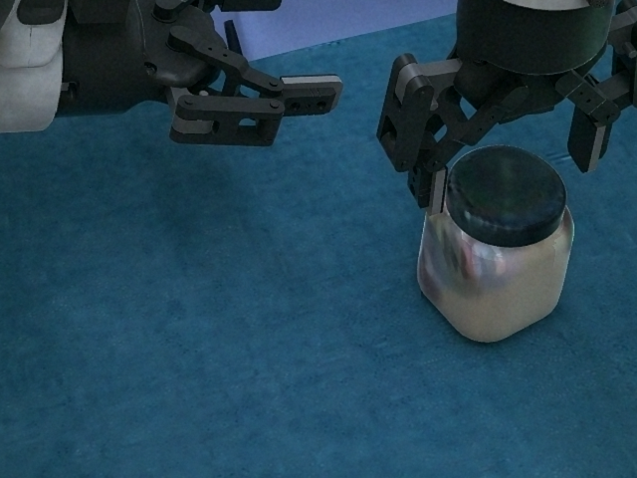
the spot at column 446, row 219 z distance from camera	938 millimeters
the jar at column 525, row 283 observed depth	942 millimeters
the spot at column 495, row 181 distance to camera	933 millimeters
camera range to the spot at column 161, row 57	910 millimeters
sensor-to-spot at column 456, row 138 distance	849 millimeters
